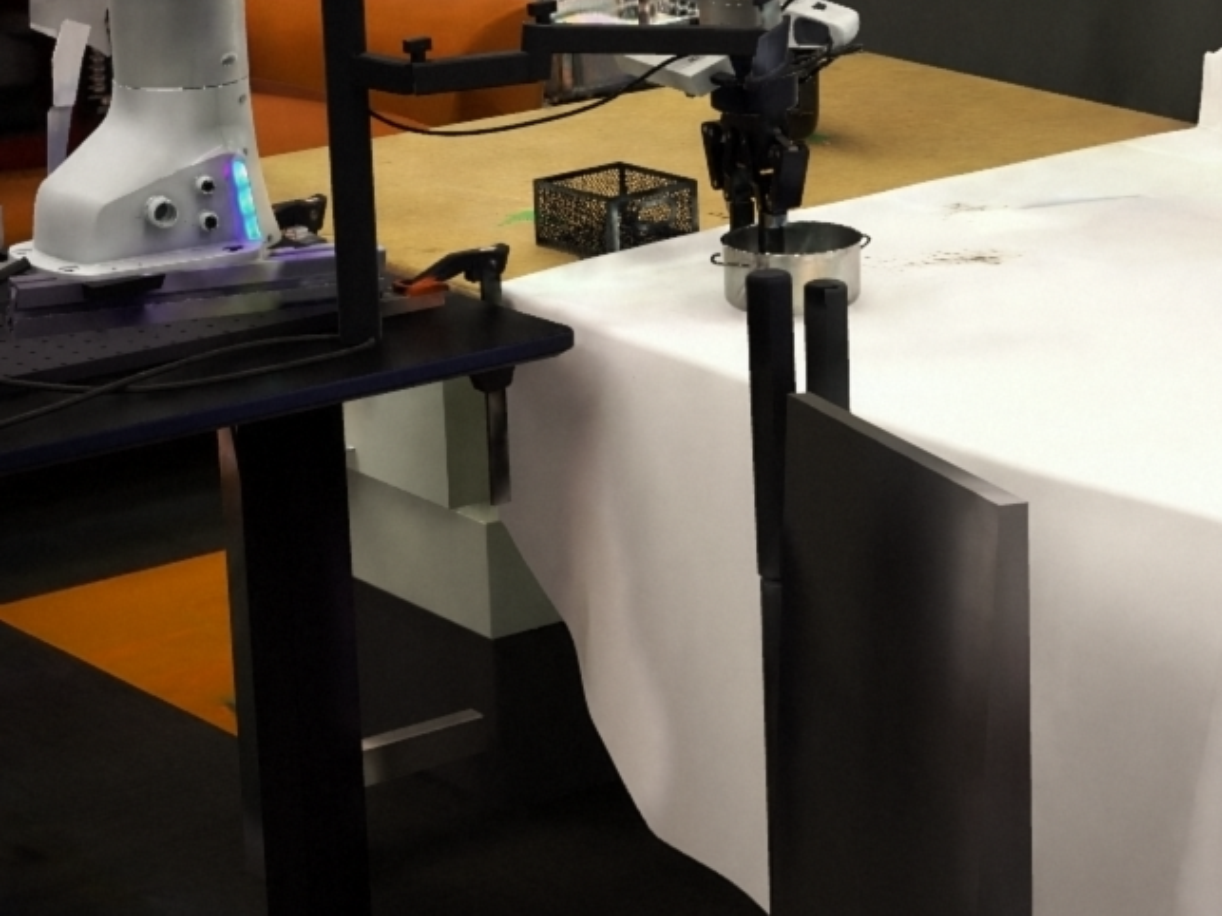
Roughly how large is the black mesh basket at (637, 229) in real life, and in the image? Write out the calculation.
Real size ≈ 15.1 cm
Opposite edges: (534, 224), (697, 190)
Size in pixels = sqrt((697 - 534)^2 + (224 - 190)^2) = 167 px
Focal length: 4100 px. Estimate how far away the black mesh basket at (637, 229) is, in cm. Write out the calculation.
Depth = focal length * real size / size in pixels = 4100 * 15.1 / 167 = 370.7 cm
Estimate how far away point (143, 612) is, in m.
4.926
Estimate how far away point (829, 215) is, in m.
3.720
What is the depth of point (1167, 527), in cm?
286.7
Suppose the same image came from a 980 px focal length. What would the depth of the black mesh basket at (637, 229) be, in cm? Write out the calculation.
Depth = focal length * real size / size in pixels = 980 * 15.1 / 167 = 88.6 cm
